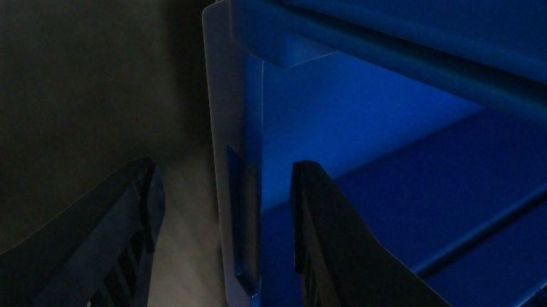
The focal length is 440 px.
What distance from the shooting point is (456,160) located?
0.556 ft

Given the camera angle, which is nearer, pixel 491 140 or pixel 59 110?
pixel 59 110

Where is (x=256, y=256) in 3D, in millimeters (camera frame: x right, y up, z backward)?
(-4, -22, -93)

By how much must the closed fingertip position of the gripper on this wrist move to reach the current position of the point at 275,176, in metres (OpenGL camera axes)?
(0.010, -0.001, -0.045)

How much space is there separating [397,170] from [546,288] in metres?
0.059

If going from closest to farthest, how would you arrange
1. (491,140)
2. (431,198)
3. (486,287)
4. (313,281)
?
(313,281) → (486,287) → (431,198) → (491,140)

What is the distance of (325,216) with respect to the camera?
0.221 feet

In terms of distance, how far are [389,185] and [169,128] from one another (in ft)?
0.278

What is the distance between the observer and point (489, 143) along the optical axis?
0.177m

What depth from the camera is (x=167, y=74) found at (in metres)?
0.102

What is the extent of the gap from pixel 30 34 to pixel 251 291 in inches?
2.76

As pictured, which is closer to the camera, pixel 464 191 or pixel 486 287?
pixel 486 287

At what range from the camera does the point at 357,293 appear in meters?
0.049

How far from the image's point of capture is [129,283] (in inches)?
3.20

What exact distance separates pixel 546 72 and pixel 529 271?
11.9 centimetres

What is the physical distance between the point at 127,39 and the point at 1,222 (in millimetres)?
51

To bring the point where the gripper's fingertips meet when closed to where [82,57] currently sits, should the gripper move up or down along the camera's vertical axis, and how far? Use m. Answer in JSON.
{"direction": "up", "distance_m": 0.026}

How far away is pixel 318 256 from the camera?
62 mm

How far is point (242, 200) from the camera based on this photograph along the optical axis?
0.087 metres

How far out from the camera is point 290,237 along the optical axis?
13.9 centimetres

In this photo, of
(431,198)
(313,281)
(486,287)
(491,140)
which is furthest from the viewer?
(491,140)

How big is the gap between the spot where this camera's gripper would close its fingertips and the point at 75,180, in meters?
0.038

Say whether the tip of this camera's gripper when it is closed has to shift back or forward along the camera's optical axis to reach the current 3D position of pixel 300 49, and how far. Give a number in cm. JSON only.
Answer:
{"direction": "back", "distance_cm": 4.0}

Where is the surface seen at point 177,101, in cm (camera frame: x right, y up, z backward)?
(-2.3, 1.3, -10.7)

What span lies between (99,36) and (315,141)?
0.246 ft

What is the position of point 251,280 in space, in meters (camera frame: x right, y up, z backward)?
(-0.005, -0.029, -0.101)

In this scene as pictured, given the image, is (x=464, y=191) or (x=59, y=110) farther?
(x=464, y=191)
